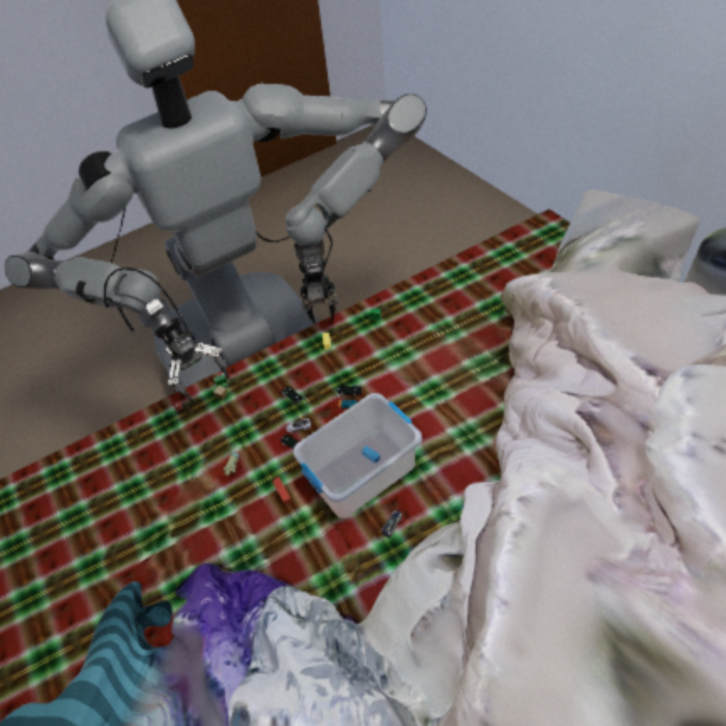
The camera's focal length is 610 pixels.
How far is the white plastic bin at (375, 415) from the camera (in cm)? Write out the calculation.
Physical span ≈ 27.0 cm
Edges: (313, 487), (408, 417)
Span in pixels = sqrt((408 - 313)^2 + (487 - 417)^2) = 118 px
Distance from the camera = focal length * physical span / span in pixels = 610 * 27.0 / 118 = 139.6 cm
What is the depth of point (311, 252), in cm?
151.2
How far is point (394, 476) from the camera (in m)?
1.42
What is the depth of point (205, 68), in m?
2.81
